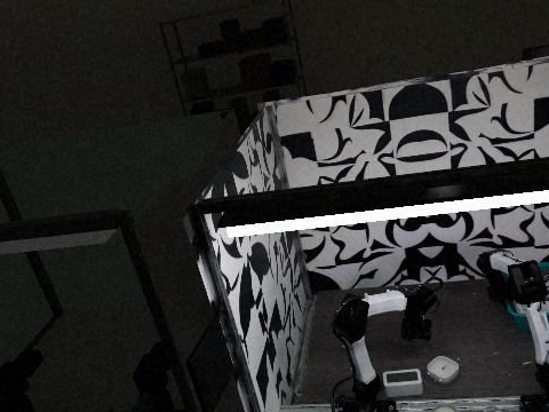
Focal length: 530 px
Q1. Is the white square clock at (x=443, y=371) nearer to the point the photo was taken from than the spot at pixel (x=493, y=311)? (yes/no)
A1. Yes.

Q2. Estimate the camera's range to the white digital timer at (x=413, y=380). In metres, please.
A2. Around 1.87 metres.

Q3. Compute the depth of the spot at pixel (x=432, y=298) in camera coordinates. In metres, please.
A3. Around 1.85 metres.

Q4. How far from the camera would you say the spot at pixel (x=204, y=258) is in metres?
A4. Around 1.36 metres.

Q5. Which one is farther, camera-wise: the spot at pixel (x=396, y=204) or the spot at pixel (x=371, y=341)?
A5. The spot at pixel (x=371, y=341).

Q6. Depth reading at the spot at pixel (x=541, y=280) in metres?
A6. Around 1.70 metres.

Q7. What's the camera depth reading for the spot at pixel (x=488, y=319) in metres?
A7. Around 2.15 metres.

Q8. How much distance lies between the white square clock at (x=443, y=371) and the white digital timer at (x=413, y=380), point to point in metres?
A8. Around 0.12 metres.

